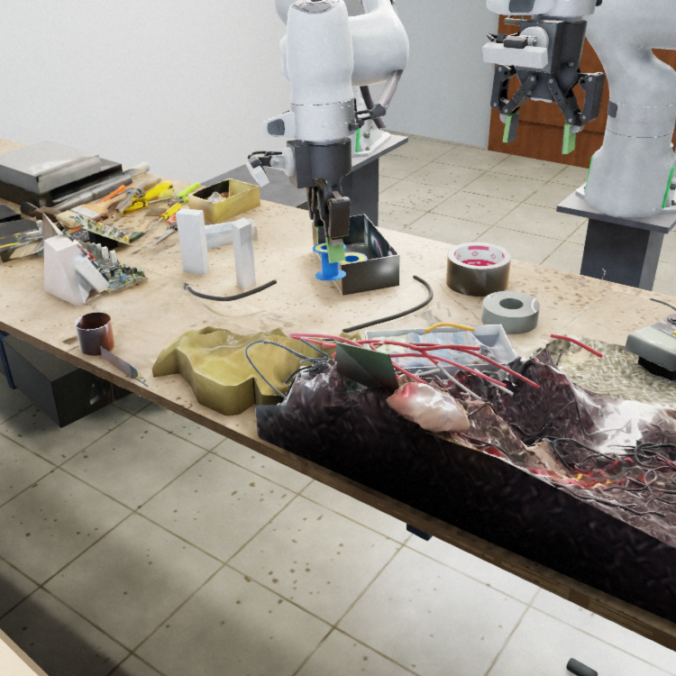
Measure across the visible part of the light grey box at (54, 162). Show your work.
True span ≈ 20.1 cm
Opposite edges: (1, 180), (89, 151)
Apparent span = √((89 − 1)² + (180 − 151)²) = 93 px
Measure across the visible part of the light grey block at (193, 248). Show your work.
True span ≈ 11.3 cm
Opposite edges: (189, 209), (196, 273)
Apparent span = √((196 − 189)² + (273 − 209)²) = 64 px
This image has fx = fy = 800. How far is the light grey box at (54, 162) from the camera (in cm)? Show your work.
Distance = focal length × true span / apparent span = 800 × 20.1 / 93 = 172.9 cm
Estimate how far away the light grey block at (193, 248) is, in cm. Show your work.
Distance = focal length × true span / apparent span = 800 × 11.3 / 64 = 141.2 cm
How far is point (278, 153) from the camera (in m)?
1.174
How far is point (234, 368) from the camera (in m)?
1.034
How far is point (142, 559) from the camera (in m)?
1.885
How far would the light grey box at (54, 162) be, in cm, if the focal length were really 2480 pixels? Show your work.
Distance = focal length × true span / apparent span = 2480 × 20.1 / 93 = 536.0 cm
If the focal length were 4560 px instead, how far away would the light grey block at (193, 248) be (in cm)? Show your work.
Distance = focal length × true span / apparent span = 4560 × 11.3 / 64 = 805.1 cm
